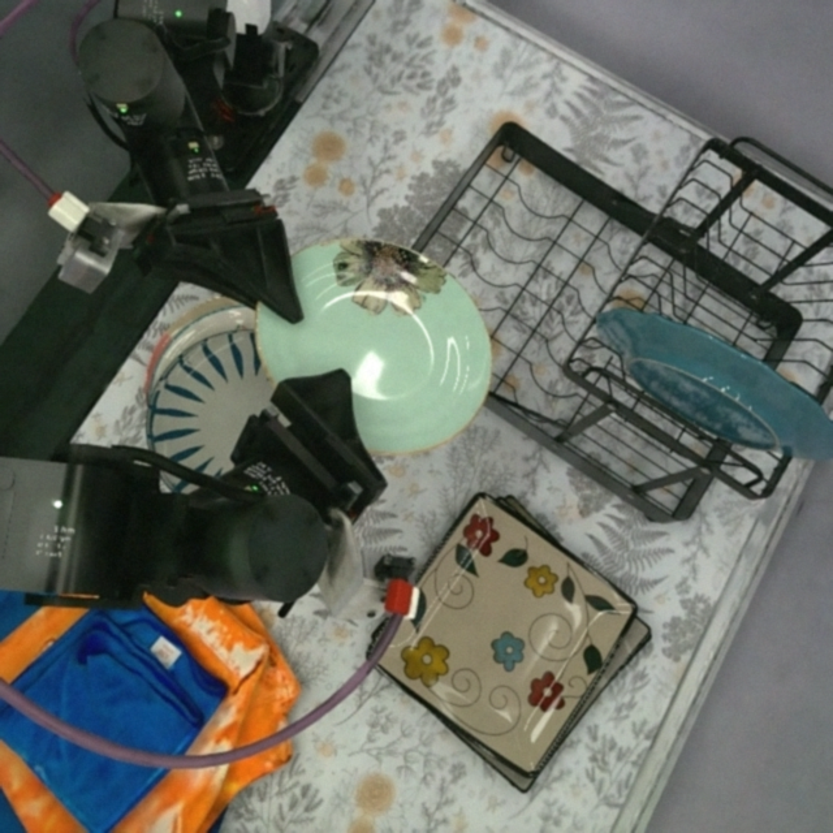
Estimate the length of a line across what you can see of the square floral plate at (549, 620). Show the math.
True span ≈ 21.6 cm
Opposite edges: (444, 722), (566, 548)
Span in pixels = √((566 - 444)² + (722 - 548)²) = 213 px
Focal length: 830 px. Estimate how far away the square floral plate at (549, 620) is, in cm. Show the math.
Depth = focal length × true span / span in pixels = 830 × 21.6 / 213 = 84.2 cm
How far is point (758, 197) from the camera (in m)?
1.029
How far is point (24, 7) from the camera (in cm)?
48.8
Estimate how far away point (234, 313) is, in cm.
88.1
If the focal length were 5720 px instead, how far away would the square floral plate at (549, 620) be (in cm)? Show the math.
Depth = focal length × true span / span in pixels = 5720 × 21.6 / 213 = 580.1 cm
